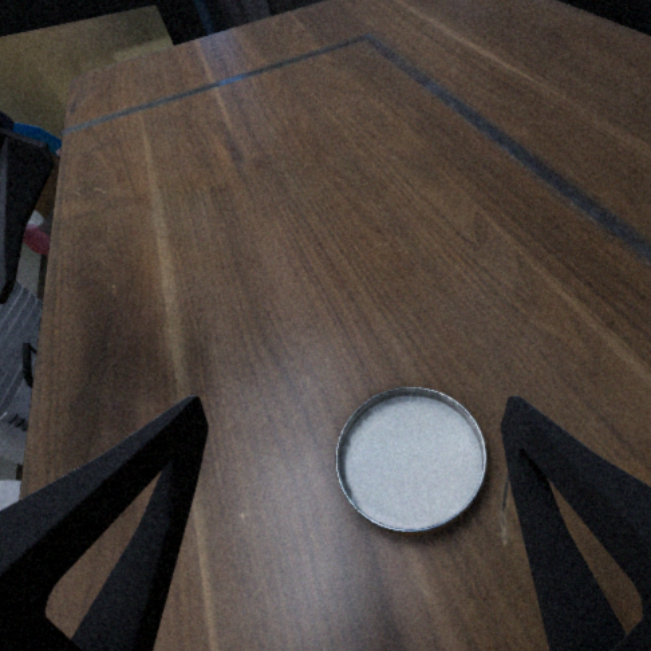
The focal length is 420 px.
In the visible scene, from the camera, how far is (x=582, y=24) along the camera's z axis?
0.537 metres

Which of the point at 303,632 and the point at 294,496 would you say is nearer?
the point at 303,632

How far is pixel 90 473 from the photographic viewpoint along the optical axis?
0.279 feet

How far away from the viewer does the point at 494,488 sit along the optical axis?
0.728 ft

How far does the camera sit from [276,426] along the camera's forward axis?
276 millimetres

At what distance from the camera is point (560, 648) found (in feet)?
0.282

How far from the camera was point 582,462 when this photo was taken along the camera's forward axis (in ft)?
0.259

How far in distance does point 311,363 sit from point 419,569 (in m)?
0.147

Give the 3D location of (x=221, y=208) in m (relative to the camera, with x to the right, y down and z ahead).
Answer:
(-0.103, -0.119, 0.440)

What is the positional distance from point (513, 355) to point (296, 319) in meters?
0.161

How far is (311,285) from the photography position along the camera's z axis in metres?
0.347

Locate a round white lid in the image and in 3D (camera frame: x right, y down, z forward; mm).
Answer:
(394, 478), at (40, 88, 234)

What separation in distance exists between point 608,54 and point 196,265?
1.766ft

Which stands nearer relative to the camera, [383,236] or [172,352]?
[172,352]

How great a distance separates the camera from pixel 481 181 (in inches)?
15.08

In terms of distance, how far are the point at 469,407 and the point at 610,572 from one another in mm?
106

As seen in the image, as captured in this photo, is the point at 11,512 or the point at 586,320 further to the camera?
the point at 586,320

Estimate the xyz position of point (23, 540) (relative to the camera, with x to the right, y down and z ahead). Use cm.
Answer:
(-4.6, 3.3, 6.8)
